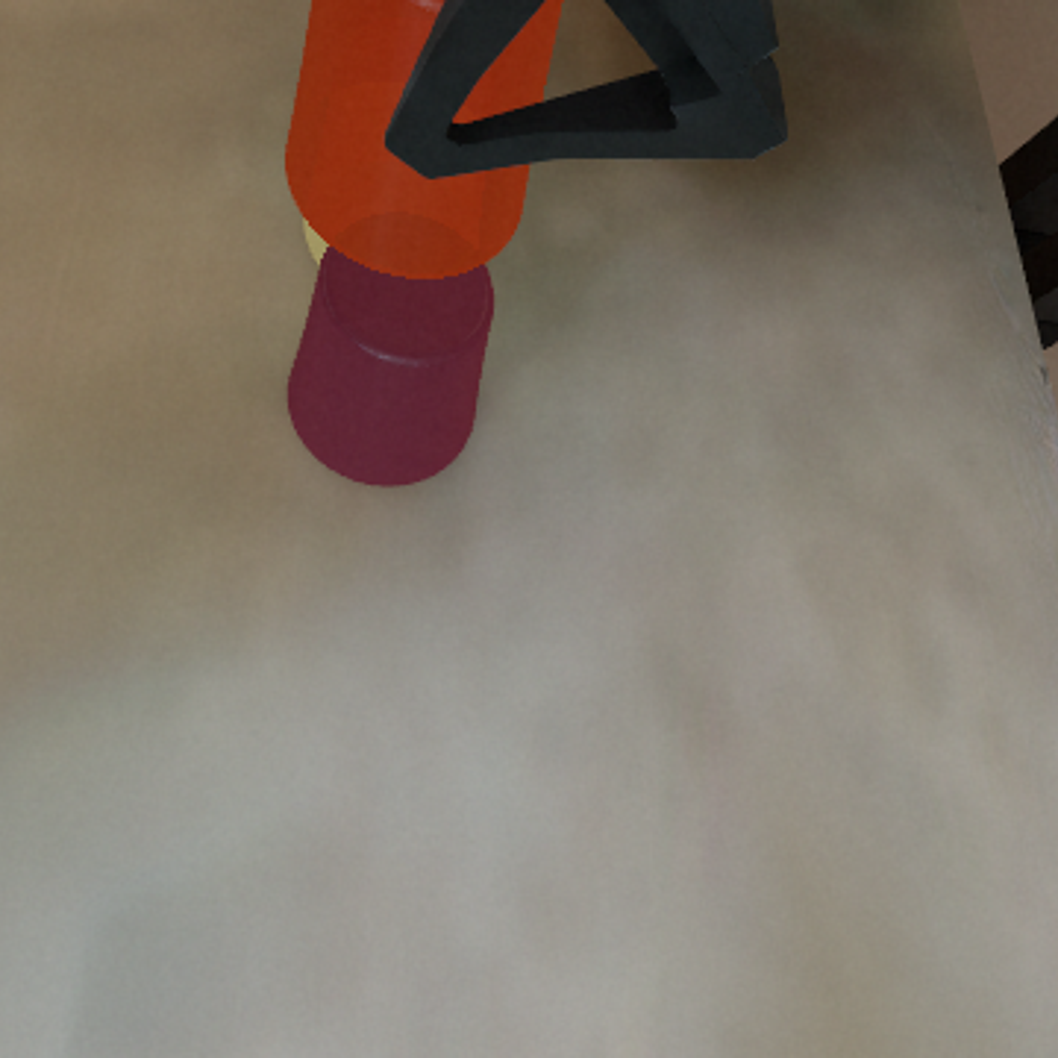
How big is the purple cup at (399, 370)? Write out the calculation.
Real size ≈ 6.5 cm
Opposite edges: (296, 352), (478, 384)
Apparent size = sqrt((478 - 296)^2 + (384 - 352)^2) = 185 px
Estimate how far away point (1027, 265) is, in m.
0.617
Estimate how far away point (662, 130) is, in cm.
14.1
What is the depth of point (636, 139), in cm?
14.5
